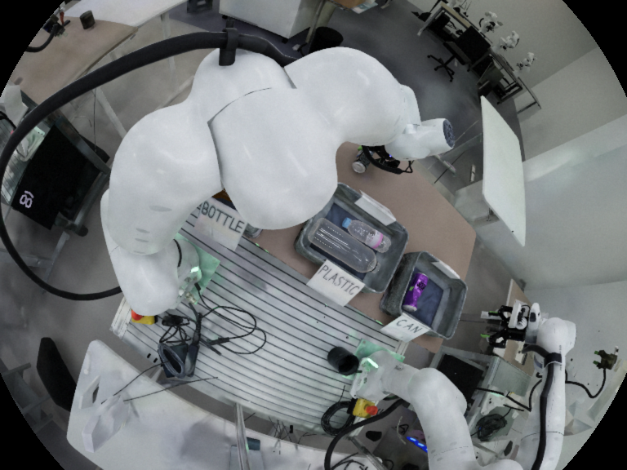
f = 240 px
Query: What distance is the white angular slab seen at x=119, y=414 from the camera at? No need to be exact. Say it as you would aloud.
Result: thirty-three centimetres
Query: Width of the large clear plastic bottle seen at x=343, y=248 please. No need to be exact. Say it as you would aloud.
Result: eight centimetres
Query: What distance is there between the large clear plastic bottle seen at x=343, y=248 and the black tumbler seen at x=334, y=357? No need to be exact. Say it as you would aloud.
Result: forty centimetres
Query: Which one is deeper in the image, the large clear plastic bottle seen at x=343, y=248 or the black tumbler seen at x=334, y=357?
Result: the black tumbler
